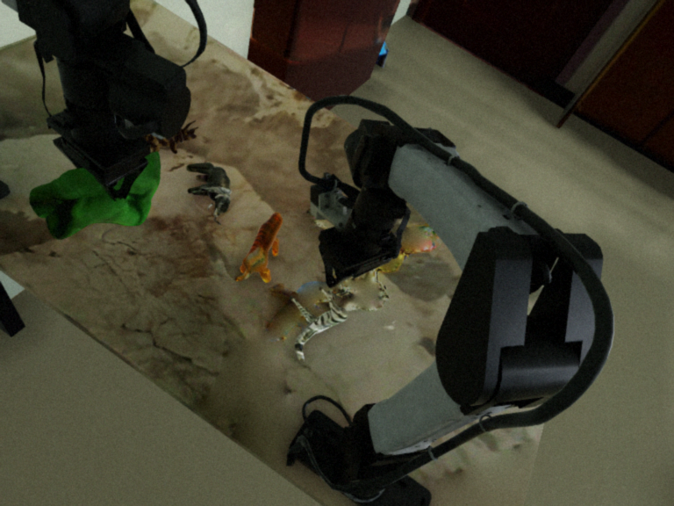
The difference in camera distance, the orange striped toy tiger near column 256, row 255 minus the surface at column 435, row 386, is 34.1 centimetres.
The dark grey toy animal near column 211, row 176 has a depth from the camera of 83.2 centimetres.
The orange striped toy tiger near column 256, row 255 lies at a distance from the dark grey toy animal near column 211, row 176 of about 19.0 centimetres.
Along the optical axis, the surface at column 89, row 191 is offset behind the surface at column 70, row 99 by 8.8 centimetres.
